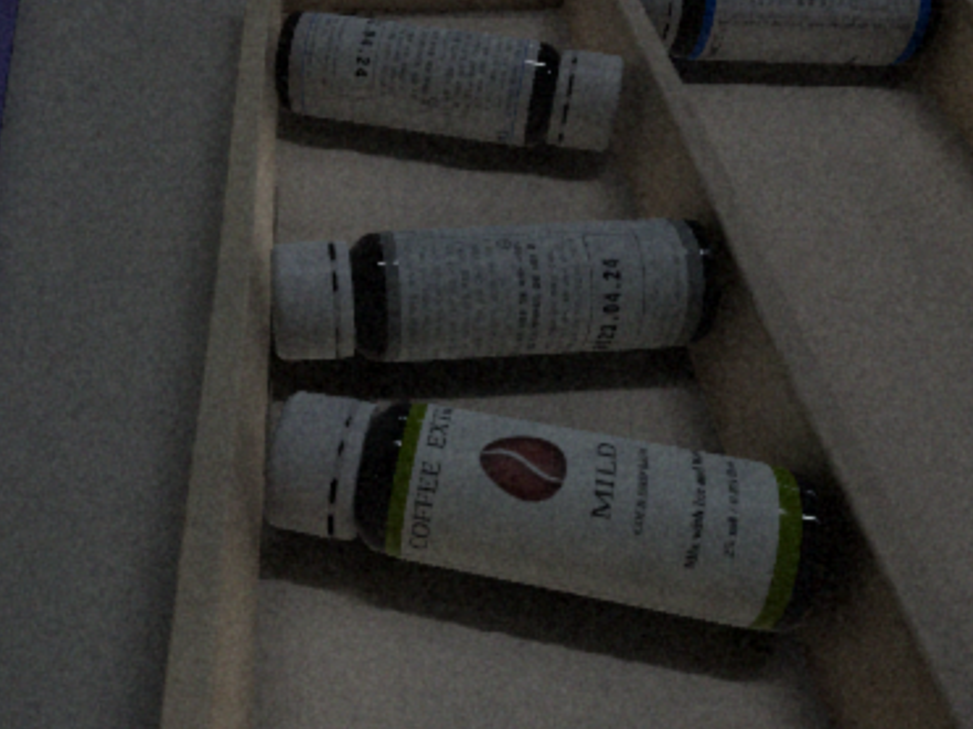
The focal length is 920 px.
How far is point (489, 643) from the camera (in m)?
0.136
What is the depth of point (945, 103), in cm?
23.1
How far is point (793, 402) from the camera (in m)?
0.138
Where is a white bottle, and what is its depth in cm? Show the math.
Location: (717, 11)
Endpoints: (682, 10), (941, 17)
Span in pixels = sqrt((941 - 682)^2 + (17 - 10)^2) = 259 px
True span ≈ 6.4 cm
Depth = focal length * true span / span in pixels = 920 * 6.4 / 259 = 22.7 cm
